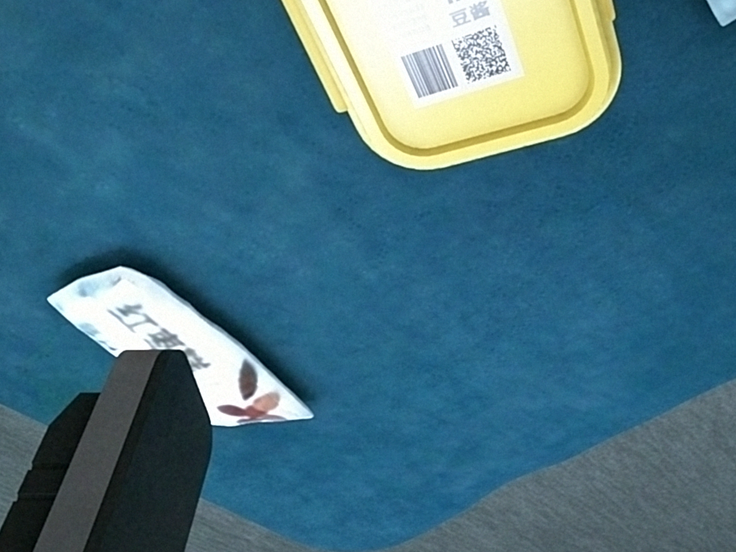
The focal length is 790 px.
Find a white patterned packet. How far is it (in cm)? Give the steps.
Location: (114, 309)
Opposite edges: (82, 277), (275, 420)
Apparent size = √((275 − 82)² + (420 − 277)²) = 240 px
Real size ≈ 10.9 cm
Depth = focal length × real size / apparent size = 790 × 10.9 / 240 = 35.9 cm
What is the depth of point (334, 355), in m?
0.375
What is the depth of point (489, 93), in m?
0.218
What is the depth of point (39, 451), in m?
0.093
